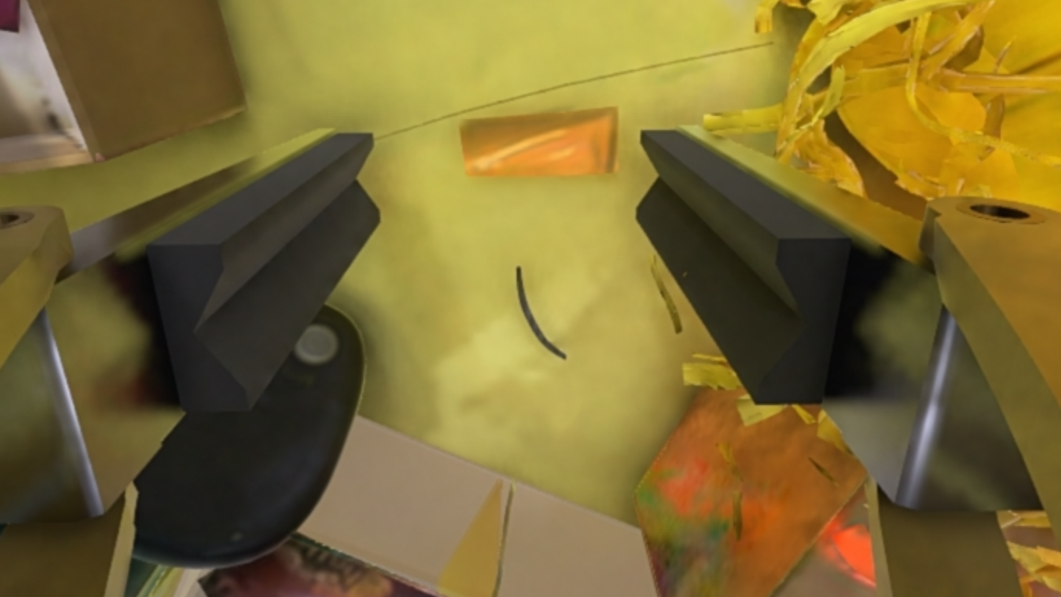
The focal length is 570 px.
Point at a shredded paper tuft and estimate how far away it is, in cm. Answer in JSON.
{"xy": [829, 47], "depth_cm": 9.6}
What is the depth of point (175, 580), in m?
0.15
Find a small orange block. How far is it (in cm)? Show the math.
Location: (492, 155)
Edge pixels: (462, 152), (618, 139)
Span in pixels = √((618 − 462)² + (152 − 139)²) = 157 px
Physical span ≈ 3.9 cm
Depth = focal length × physical span / span in pixels = 570 × 3.9 / 157 = 14.2 cm
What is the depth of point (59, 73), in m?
0.09
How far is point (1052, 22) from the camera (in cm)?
9.1
